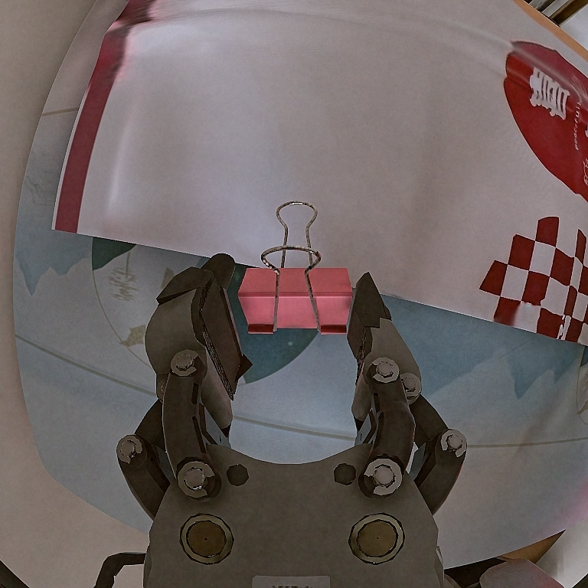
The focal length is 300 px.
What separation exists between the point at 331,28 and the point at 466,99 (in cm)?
14.4

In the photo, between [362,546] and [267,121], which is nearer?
[362,546]

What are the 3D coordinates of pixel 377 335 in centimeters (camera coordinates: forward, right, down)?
(10.2, 3.0, 1.5)

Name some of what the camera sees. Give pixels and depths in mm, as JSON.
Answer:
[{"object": "pink binder clip", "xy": [300, 302], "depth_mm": 126}]

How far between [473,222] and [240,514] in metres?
0.268

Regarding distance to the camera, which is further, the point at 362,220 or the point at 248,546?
the point at 362,220

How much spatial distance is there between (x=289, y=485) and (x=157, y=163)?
26.4 cm

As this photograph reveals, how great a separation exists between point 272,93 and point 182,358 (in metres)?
0.238

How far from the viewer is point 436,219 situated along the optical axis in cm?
22.8

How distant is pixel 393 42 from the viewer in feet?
0.656

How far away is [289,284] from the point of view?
129mm

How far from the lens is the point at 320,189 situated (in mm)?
230

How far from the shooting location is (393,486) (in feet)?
0.177

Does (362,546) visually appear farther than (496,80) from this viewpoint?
No

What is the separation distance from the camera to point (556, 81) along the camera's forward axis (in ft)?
0.583

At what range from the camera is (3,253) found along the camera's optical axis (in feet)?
0.826

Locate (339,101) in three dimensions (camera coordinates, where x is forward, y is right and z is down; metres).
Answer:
(0.217, 0.039, -0.165)

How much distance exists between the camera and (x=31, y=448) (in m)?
0.304
